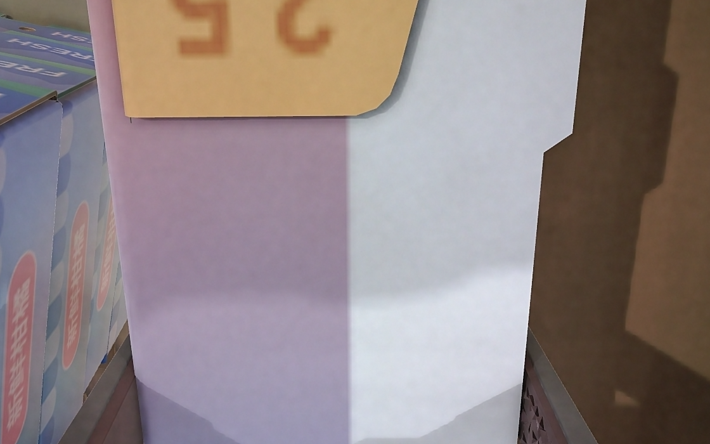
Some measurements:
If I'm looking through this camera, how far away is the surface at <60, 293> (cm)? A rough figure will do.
44 centimetres, roughly.
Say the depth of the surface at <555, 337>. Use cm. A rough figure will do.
28 centimetres from the camera.
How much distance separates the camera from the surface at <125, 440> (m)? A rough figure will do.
I'd estimate 0.17 metres.
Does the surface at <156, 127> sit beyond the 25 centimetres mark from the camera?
No
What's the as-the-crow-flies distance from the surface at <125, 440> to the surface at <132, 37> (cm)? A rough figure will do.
9 centimetres
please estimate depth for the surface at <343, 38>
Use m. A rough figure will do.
Looks like 0.15 metres.
